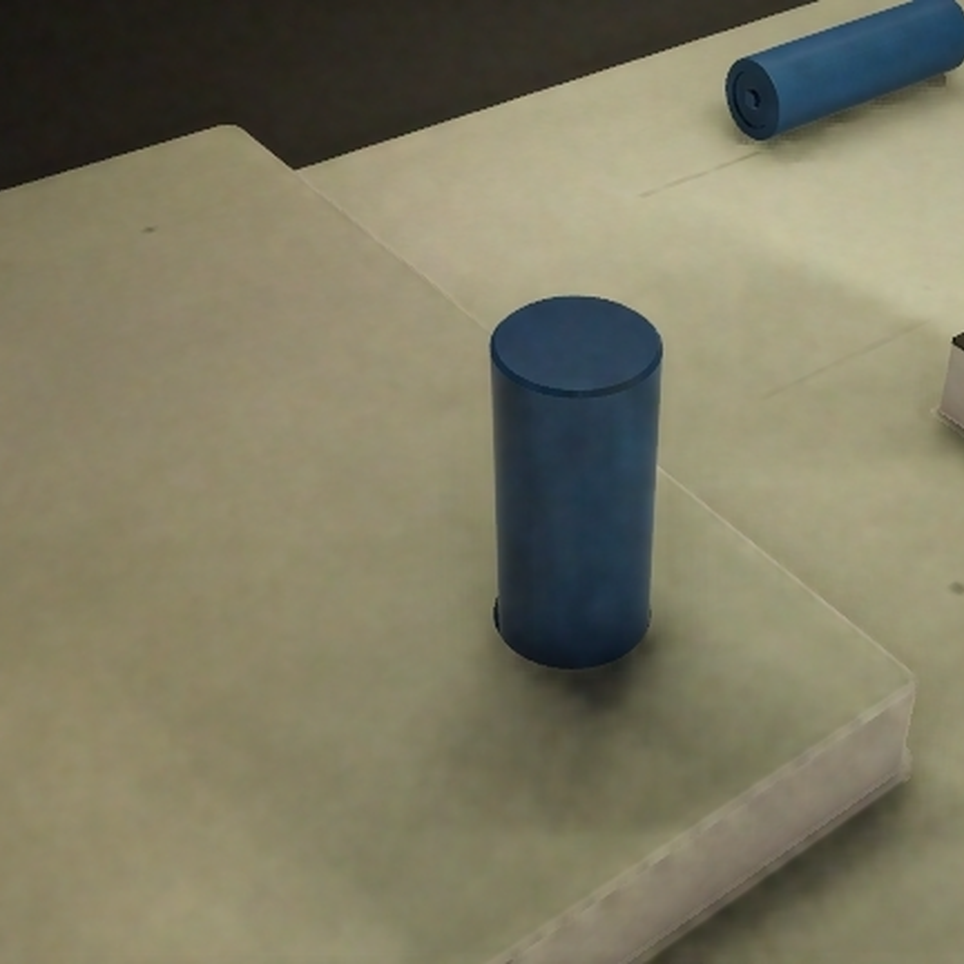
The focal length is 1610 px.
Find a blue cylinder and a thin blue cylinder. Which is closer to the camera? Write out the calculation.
Blue cylinder: at (547, 561), depth: about 15.9 cm
Thin blue cylinder: at (793, 85), depth: about 27.7 cm
Compare the depths: 15.9 < 27.7
Answer: blue cylinder
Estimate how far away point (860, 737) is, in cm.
16.6
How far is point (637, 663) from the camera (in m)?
0.170
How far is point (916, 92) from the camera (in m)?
0.303
